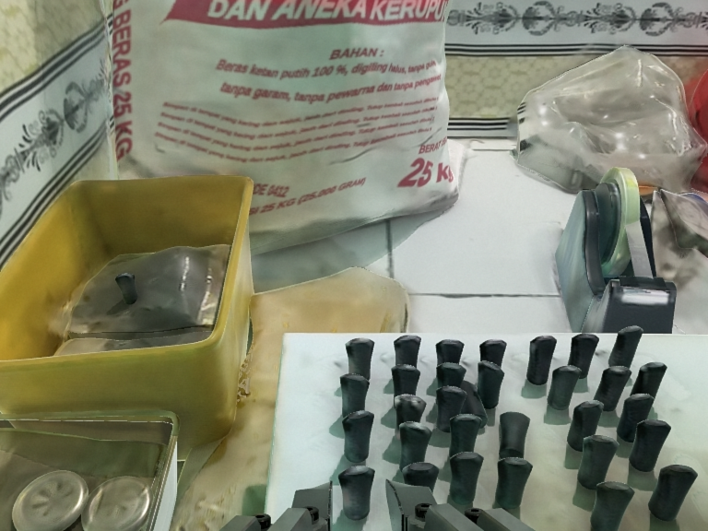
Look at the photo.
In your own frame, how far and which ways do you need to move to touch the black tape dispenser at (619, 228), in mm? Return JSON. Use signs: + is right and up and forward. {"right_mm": 225, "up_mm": 134, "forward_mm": 242}
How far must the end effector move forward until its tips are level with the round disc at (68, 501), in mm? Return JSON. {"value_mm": 97}
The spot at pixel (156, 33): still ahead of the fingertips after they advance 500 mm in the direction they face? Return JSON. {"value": false}
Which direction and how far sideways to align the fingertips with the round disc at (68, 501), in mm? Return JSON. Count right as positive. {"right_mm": -154}
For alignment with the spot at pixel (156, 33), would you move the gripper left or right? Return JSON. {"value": "left"}
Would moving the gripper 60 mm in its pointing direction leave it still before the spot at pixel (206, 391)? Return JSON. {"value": true}
